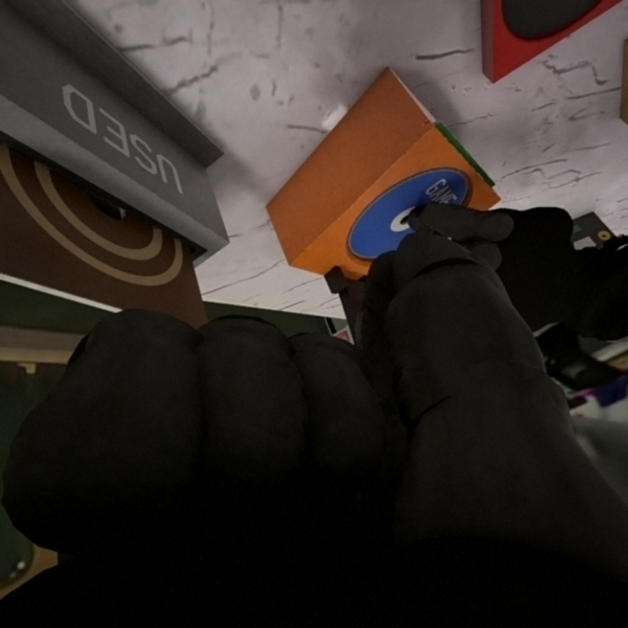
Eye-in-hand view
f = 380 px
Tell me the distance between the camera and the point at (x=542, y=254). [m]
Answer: 0.271 meters
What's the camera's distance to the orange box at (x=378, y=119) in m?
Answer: 0.300 meters
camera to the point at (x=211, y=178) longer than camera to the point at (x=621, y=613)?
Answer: yep
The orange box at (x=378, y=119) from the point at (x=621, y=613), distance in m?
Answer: 0.326 meters
